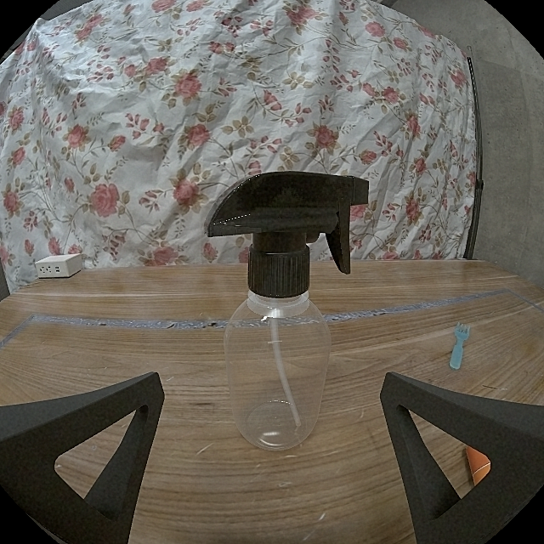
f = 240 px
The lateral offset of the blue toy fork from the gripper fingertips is 217 mm right.
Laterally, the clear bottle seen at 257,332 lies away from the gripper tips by 7 mm left.
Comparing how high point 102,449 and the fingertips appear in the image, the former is lower.
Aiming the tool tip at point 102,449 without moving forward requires 133 mm left and 97 mm down.
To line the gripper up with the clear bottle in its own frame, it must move 12 mm up.
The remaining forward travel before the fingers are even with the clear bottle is 28 mm.
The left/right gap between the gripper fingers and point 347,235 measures 41 mm right.
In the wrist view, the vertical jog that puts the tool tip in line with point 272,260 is 46 mm up.
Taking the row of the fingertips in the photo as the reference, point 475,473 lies below it.
